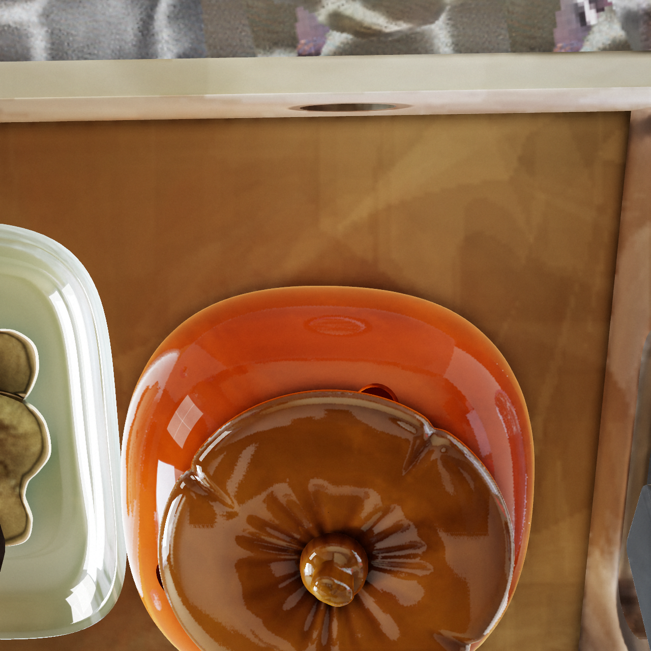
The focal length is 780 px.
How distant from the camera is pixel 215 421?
0.478ft

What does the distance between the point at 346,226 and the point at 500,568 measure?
3.41 inches

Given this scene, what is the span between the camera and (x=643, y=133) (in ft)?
0.573

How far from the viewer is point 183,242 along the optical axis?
19.0 centimetres

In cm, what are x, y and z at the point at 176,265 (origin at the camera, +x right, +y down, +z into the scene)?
(-3.6, -1.5, 19.2)

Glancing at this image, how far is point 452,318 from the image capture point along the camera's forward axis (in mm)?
164

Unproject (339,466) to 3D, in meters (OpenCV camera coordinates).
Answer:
(0.003, 0.025, 0.138)

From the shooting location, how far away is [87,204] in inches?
7.39

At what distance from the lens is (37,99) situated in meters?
0.128

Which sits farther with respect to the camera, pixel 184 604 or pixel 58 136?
pixel 58 136

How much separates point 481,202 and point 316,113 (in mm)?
45

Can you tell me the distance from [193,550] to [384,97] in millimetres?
88

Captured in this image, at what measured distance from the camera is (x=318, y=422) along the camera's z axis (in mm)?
137

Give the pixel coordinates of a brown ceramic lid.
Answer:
(360, 489)

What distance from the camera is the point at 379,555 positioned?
144 mm

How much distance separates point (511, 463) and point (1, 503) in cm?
12.6

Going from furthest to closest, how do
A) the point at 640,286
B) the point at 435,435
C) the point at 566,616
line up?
the point at 566,616 → the point at 640,286 → the point at 435,435

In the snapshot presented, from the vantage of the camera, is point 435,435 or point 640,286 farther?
point 640,286
